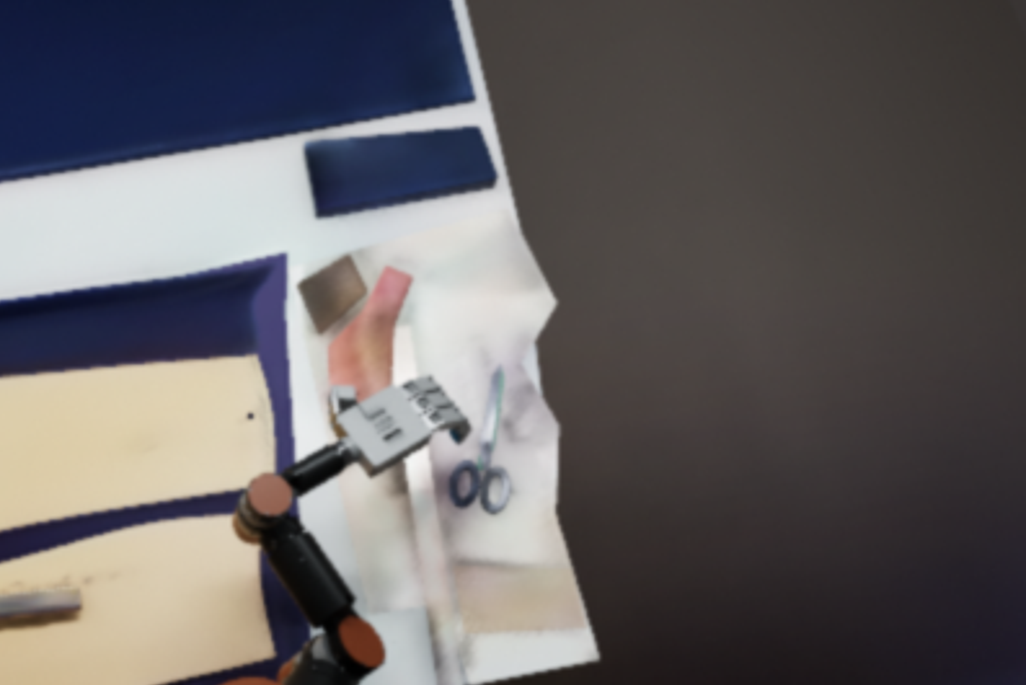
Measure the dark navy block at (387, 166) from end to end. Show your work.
Physical span ≈ 32.6 cm
Opposite edges: (307, 181), (488, 149)
Apparent span = √((488 - 307)² + (181 - 149)²) = 184 px
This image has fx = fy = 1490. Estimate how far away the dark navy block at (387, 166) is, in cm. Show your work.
Depth = focal length × physical span / apparent span = 1490 × 32.6 / 184 = 264.0 cm
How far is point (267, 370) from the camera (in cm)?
247.9
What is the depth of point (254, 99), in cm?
265.1
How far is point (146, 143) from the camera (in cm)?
260.7
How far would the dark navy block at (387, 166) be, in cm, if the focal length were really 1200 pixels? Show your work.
Depth = focal length × physical span / apparent span = 1200 × 32.6 / 184 = 212.6 cm
